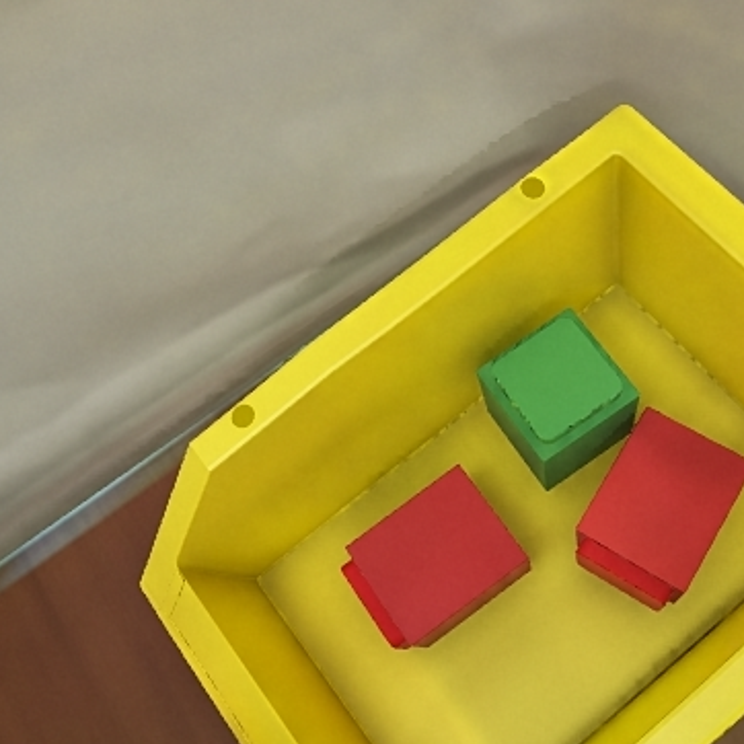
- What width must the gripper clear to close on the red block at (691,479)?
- Something like 3.1 centimetres.
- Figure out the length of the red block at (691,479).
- close to 4.7 centimetres
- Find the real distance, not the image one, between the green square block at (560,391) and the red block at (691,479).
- Close to 4.0 centimetres.
